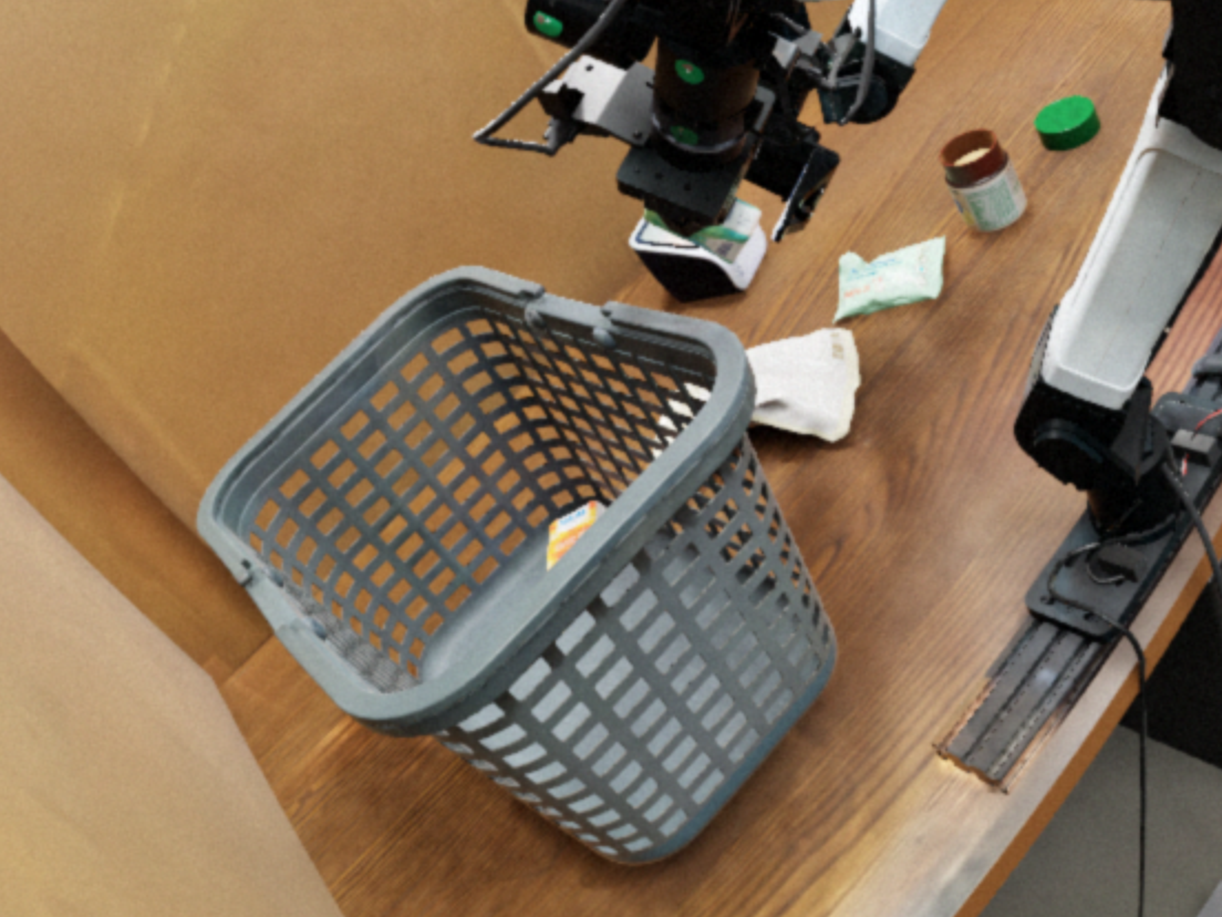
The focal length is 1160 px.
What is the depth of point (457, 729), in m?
0.598
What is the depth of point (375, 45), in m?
1.171
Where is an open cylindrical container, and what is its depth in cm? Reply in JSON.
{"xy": [972, 160], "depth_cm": 104.6}
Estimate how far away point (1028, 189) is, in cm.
106.8
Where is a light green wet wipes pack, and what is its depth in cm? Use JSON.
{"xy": [862, 297], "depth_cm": 106.5}
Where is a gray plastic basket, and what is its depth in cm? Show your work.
Pixel: (552, 663)
Edge pixels: (378, 733), (750, 361)
Span in pixels = √((750 - 378)² + (733 - 361)²) = 526 px
True span ≈ 27.5 cm
Depth = focal length · true span / span in pixels = 1160 · 27.5 / 526 = 60.6 cm
